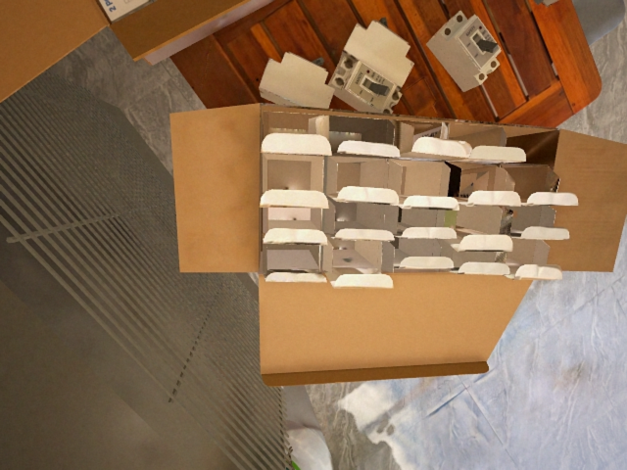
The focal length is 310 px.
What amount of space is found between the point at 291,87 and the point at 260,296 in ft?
0.755

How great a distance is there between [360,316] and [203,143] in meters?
0.248

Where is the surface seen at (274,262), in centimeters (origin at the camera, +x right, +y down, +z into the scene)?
(-4.3, 3.1, 34.0)

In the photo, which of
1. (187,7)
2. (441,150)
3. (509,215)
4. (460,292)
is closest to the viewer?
(187,7)

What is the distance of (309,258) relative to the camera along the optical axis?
363 millimetres

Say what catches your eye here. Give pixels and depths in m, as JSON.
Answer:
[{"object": "white circuit breaker", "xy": [467, 45], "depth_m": 0.345}, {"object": "open carton", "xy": [297, 129], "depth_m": 0.379}, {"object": "tipped white breaker", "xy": [280, 83], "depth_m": 0.337}]

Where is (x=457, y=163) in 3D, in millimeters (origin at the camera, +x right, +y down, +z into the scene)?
(154, -77, 329)

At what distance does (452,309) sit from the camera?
0.372 metres

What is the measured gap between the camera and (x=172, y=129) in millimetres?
259

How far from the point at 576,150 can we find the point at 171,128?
0.410 m

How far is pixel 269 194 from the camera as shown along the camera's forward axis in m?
0.267

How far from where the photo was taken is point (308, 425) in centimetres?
76.9

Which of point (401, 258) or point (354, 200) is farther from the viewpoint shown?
point (401, 258)

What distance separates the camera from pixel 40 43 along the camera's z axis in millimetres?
259

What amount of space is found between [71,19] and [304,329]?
0.360 metres

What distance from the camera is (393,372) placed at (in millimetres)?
408

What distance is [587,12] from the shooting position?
80.2 cm

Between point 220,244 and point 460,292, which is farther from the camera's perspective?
point 460,292
